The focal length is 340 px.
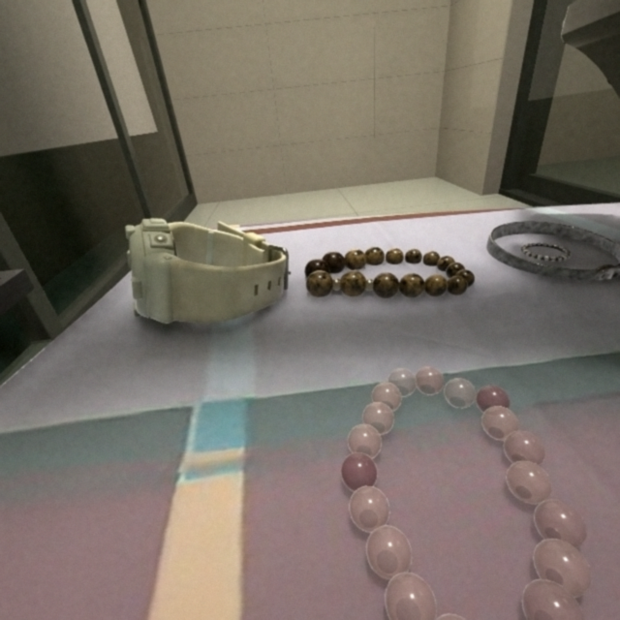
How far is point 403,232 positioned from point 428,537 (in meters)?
0.172

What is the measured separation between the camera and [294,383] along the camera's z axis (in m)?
0.103

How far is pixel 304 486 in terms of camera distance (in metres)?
0.075

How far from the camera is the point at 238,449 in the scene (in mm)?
84

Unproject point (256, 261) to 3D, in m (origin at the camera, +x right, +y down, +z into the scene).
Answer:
(-0.025, -0.022, 0.158)

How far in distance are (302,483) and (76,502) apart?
1.93 inches

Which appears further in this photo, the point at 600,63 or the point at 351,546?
the point at 600,63

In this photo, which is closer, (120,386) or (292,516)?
(292,516)

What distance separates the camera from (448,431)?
0.086m

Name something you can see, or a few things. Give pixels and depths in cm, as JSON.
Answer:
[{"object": "pink bead bracelet", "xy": [558, 546], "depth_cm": 5.6}, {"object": "cream watch", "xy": [213, 268], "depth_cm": 11.7}, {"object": "brown bead bracelet", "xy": [457, 280], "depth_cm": 14.0}, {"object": "silver bangle", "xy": [577, 274], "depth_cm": 14.8}, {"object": "sparkly silver ring", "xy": [567, 253], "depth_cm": 16.8}]

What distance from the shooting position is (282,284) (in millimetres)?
146

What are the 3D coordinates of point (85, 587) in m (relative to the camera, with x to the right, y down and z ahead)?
(-0.040, 0.049, 0.061)

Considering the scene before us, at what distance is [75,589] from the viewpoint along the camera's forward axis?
0.060 m

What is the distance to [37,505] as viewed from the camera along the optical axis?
0.242 feet

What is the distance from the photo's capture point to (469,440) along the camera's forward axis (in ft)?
0.273

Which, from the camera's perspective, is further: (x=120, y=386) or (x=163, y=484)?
(x=120, y=386)

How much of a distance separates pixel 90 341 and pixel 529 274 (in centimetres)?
18.5

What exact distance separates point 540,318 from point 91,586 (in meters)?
0.146
